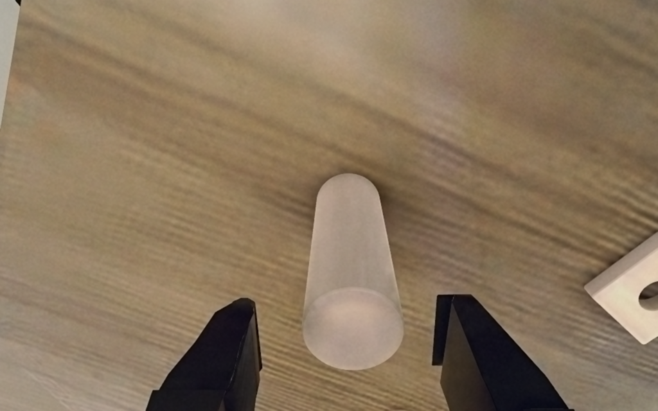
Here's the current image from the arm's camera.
The depth of the tall wooden cylinder seen at 364,280 is 12.5 centimetres.
The scene depth at the wooden square block seen at 631,281 is 21.1 centimetres.
Relative to the camera, the surface at 469,273 sits at a depth of 22.3 centimetres.
The camera's distance to the surface at 22,156 comes out to 20.3 centimetres.
In this photo, of the surface at 69,278 and the surface at 365,270, the one closer to the camera is the surface at 365,270.
The estimated distance from the surface at 174,149 to the wooden square block seen at 631,281 is 21.9 centimetres.
The additional distance from the camera to the surface at 174,149, beyond the surface at 305,325, is 7.4 centimetres.
The direct distance between the tall wooden cylinder seen at 364,280 and the surface at 469,273 works out to 11.5 centimetres.
